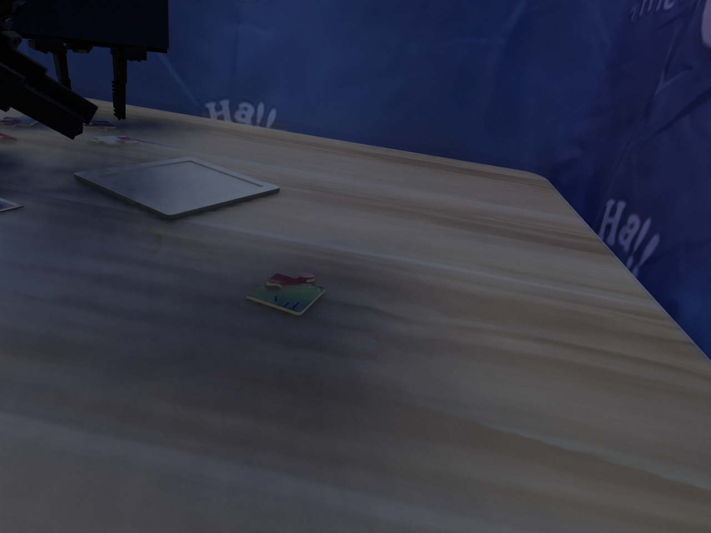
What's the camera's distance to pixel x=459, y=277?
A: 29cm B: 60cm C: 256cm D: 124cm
A: 29cm
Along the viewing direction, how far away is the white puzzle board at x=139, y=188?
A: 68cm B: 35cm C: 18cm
B: 35cm
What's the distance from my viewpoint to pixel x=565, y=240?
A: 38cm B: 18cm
A: 38cm
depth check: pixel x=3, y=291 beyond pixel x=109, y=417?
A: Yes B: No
A: Yes
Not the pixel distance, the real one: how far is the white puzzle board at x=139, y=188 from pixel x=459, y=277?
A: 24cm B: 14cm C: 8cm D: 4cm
A: 24cm
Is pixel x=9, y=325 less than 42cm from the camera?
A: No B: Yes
B: Yes
